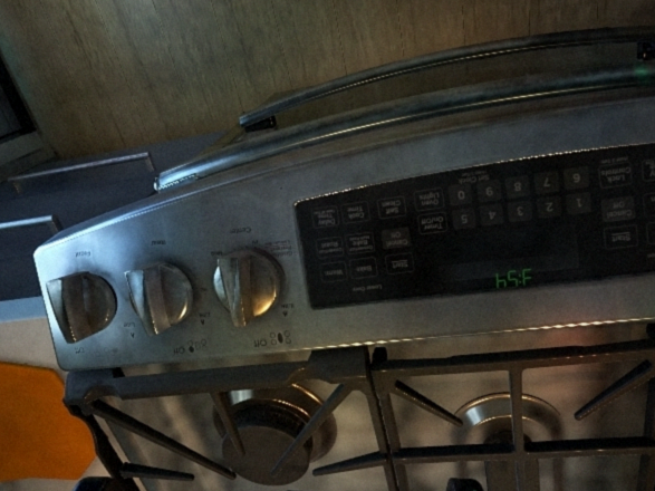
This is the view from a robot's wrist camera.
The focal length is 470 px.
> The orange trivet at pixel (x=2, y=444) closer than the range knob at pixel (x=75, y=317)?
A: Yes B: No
B: No
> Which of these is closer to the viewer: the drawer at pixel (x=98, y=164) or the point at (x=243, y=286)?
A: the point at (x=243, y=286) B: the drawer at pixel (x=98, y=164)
A: the point at (x=243, y=286)
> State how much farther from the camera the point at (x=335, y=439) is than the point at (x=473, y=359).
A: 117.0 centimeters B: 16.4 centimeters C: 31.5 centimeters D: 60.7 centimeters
B: 16.4 centimeters
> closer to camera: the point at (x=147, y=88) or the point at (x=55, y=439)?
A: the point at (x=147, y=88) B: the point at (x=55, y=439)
B: the point at (x=55, y=439)
